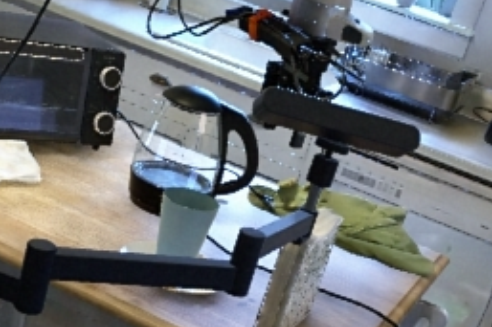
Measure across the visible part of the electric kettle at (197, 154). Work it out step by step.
Actual size: about 21.6 cm
Opposite edges: (139, 137), (256, 171)
Apparent size = sqrt((256 - 139)^2 + (171 - 137)^2) = 122 px
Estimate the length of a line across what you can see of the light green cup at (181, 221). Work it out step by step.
Actual size: about 7.7 cm
Opposite edges: (159, 219), (210, 225)
Apparent size = sqrt((210 - 159)^2 + (225 - 219)^2) = 51 px
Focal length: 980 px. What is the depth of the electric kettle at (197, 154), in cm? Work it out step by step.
Depth = focal length * actual size / apparent size = 980 * 21.6 / 122 = 173.5 cm
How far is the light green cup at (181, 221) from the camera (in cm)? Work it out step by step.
Depth = focal length * actual size / apparent size = 980 * 7.7 / 51 = 148.0 cm
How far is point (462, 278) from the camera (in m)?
2.883
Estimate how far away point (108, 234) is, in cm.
162.0
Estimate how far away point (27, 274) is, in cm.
76.4
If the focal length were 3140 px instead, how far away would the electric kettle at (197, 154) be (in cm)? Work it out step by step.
Depth = focal length * actual size / apparent size = 3140 * 21.6 / 122 = 555.9 cm
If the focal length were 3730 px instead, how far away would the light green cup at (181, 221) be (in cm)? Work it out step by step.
Depth = focal length * actual size / apparent size = 3730 * 7.7 / 51 = 563.2 cm
